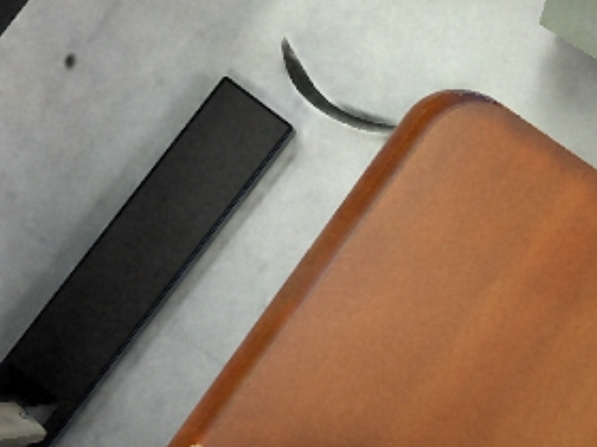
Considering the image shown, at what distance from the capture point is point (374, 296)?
0.269m

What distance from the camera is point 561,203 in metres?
0.267

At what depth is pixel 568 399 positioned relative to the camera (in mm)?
263

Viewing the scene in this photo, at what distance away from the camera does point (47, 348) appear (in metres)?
0.993

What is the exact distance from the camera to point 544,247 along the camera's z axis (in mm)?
266

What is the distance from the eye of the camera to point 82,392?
3.237 ft

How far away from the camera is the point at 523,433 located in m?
0.264

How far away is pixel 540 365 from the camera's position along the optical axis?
26.4cm

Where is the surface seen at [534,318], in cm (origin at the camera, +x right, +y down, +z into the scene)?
(4.7, 1.9, 26.5)

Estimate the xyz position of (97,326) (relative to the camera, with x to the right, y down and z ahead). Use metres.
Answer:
(-0.147, 0.076, 0.990)

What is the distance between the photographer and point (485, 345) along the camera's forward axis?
266 mm

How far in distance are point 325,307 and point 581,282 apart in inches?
2.04

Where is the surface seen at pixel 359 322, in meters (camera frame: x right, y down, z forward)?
(0.012, 0.020, 0.269)

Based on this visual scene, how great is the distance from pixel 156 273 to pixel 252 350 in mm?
722
